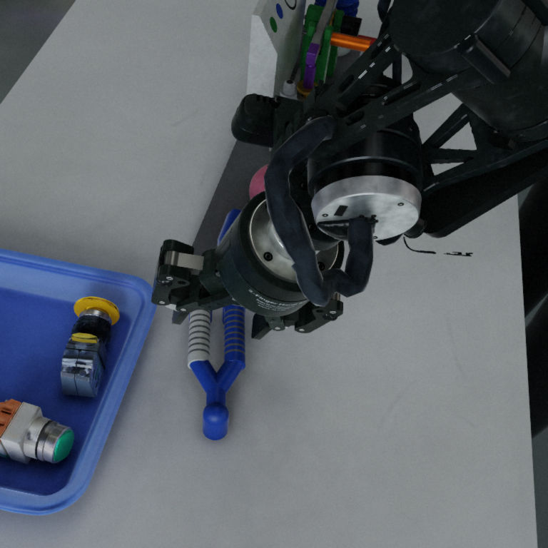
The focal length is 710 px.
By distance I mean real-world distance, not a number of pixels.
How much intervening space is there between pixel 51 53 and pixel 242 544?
0.654 m

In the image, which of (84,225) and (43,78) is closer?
(84,225)

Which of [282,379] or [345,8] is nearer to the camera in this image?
[282,379]

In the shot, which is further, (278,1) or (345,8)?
(345,8)

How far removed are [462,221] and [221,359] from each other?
1.009 feet

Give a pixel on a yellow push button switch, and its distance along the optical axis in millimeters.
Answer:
(83, 382), 561 millimeters

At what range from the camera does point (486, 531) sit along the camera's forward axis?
0.543 metres

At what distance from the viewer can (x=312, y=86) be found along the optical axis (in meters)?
0.772

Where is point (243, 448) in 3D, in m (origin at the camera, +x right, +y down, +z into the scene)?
(-0.024, 0.140, 0.569)

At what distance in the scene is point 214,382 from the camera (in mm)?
569

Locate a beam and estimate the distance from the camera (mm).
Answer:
[317,42], 748 mm

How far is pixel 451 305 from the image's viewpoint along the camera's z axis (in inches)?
26.89

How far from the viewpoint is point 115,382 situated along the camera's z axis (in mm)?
559

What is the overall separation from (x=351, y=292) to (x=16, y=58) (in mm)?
2055

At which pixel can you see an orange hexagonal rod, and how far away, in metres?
(361,46), 0.762 metres

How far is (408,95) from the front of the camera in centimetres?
30.4

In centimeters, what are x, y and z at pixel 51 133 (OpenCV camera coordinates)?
(-24.9, -15.7, 79.2)

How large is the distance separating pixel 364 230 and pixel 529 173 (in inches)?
3.34

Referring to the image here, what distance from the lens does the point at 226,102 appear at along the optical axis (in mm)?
855

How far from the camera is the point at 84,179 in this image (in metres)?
0.750
